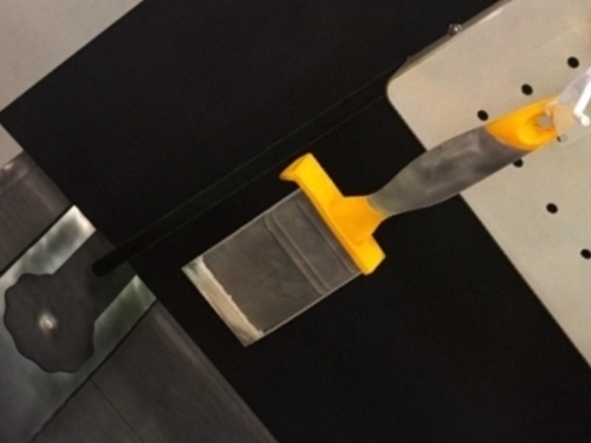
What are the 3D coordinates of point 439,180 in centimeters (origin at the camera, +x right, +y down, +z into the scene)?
(6.6, -1.9, 80.6)

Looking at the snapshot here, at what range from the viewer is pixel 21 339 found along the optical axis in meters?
0.994

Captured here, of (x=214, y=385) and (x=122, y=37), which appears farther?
(x=214, y=385)

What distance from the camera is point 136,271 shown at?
1.075 meters

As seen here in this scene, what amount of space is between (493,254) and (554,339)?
2.36 inches

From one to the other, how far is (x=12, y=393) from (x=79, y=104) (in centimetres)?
17.1

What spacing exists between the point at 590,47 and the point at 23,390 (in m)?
0.378

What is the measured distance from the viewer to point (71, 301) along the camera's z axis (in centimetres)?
103.1

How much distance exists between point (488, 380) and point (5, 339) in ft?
0.900

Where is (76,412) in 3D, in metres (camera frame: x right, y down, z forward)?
(-0.126, 0.110, 1.009)

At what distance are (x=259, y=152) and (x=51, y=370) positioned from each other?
0.171 m

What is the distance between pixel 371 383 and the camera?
3.415 feet

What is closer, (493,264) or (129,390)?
(493,264)

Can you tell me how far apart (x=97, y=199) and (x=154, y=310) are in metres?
0.080

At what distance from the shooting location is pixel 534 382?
0.986 m

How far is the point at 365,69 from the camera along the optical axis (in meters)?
0.921

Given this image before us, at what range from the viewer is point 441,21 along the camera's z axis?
0.886 m

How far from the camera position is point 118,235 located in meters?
1.065

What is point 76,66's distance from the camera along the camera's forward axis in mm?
1001

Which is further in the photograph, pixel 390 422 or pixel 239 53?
pixel 390 422

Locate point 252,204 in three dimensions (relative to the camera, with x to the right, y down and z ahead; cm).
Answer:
(-2.5, -0.9, 100.7)
